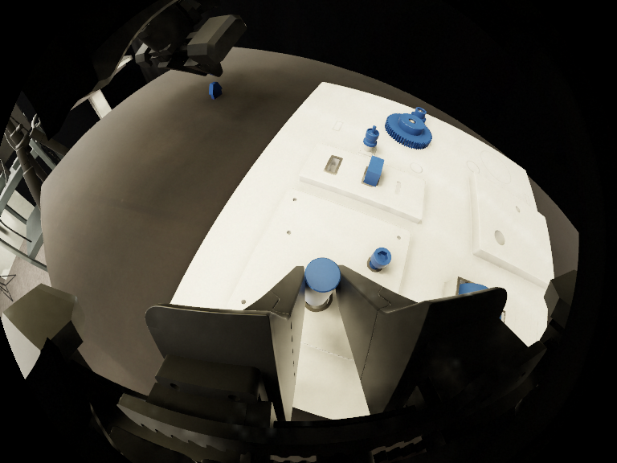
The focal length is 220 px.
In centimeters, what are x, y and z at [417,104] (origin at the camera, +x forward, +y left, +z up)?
(29.4, -18.1, 21.0)

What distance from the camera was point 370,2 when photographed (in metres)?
0.38

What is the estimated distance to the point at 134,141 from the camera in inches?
9.64

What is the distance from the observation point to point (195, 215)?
0.623ft

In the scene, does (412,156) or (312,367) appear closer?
(312,367)

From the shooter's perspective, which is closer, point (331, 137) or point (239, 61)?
point (331, 137)

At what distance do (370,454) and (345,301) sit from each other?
64 millimetres

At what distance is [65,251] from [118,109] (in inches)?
13.64

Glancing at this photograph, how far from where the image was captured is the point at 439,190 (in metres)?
0.20

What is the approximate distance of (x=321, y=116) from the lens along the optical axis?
24.7 centimetres

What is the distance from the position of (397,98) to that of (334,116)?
14.5 centimetres

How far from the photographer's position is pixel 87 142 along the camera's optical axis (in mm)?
262

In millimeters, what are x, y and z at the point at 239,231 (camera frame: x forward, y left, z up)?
(175, 57, 0)

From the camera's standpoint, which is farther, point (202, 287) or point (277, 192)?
point (277, 192)

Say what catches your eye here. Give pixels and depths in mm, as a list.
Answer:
- blue peg (317, 291): 91 mm
- blue rectangular plug (377, 165): 179 mm

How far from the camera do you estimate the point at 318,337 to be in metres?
0.13

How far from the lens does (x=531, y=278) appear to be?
15.0 centimetres

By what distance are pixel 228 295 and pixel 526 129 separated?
0.82 m
